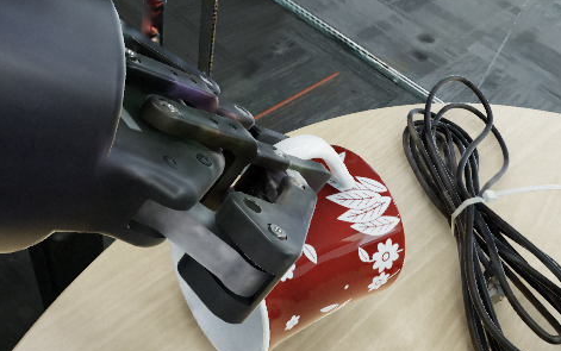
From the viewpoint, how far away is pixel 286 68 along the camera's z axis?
70.86 inches

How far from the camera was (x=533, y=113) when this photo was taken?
545 millimetres

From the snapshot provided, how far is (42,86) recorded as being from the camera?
99 millimetres

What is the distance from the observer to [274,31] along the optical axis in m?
1.94

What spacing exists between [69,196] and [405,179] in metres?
0.36

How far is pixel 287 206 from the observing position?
15.5 cm

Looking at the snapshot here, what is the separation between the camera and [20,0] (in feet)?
0.32

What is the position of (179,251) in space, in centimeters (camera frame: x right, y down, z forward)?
(-5.6, 4.3, 29.9)

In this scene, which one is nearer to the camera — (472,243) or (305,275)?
(305,275)

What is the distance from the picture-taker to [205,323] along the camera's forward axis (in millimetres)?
296

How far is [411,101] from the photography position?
1815 mm

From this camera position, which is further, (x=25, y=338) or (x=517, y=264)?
(x=517, y=264)

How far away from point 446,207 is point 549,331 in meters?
0.11

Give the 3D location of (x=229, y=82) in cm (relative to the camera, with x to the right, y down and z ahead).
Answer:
(-16.1, -29.3, 168.6)

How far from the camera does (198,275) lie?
0.455 ft

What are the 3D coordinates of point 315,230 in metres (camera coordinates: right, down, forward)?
(0.016, 0.026, 0.251)

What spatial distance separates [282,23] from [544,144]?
1.59 metres

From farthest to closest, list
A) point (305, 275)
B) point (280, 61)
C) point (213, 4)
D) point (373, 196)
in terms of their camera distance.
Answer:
point (280, 61), point (213, 4), point (373, 196), point (305, 275)

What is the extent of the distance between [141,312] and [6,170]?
0.754 ft

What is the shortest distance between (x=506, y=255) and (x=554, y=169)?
0.574 ft

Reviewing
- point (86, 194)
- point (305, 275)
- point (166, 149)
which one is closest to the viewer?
point (86, 194)

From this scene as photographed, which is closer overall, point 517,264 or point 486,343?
point 486,343

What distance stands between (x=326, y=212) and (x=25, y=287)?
3.363 feet
